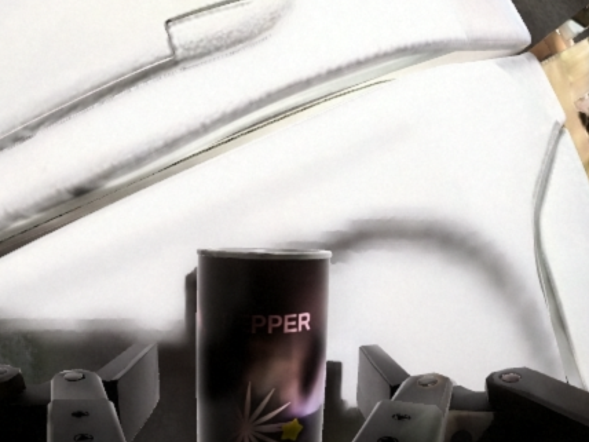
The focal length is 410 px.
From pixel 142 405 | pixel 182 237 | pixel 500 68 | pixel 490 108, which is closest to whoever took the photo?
pixel 142 405

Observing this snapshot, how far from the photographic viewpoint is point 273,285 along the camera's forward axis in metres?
0.11

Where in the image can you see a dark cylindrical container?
[255,349]

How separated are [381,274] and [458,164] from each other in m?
0.05

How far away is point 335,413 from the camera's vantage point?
5.97 inches

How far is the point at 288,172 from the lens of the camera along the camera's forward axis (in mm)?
152

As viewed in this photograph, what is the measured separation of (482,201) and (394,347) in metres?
0.07

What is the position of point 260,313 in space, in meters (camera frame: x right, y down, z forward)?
(-0.009, 0.025, 0.108)

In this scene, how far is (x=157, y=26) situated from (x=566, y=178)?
23.6 cm

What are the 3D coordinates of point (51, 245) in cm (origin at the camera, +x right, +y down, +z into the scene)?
(-9.6, 1.2, 14.4)

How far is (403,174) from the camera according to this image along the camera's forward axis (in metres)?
0.15

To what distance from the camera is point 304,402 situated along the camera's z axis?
11.3 cm

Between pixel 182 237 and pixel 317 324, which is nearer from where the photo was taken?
pixel 317 324

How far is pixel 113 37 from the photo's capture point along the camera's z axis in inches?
5.21

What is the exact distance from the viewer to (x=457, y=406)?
0.264 feet

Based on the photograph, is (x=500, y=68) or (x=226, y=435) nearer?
(x=226, y=435)

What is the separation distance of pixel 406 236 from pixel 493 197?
0.140 ft

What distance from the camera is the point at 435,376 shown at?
8.8cm
